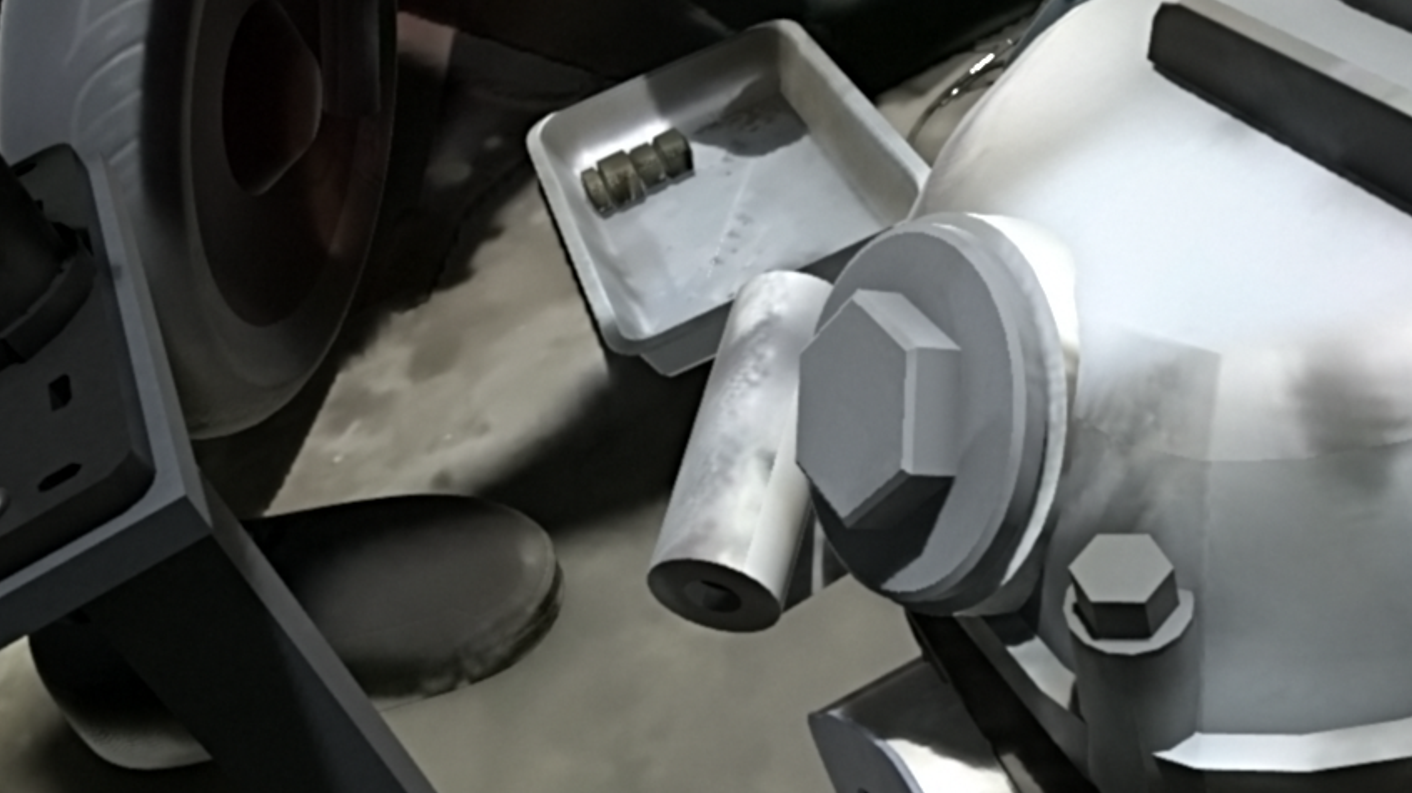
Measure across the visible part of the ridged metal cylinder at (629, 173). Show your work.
Physical size ~ 8.1 cm
Edges: (587, 195), (689, 144)
Apparent size = sqrt((689 - 587)**2 + (195 - 144)**2) = 114 px
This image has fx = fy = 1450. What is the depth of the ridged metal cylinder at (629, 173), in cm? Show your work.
Depth = focal length * physical size / apparent size = 1450 * 8.1 / 114 = 103.0 cm
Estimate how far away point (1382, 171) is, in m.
0.135
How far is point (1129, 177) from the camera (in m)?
0.151
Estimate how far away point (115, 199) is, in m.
0.450
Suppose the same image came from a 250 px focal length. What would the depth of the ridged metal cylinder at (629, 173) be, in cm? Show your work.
Depth = focal length * physical size / apparent size = 250 * 8.1 / 114 = 17.8 cm
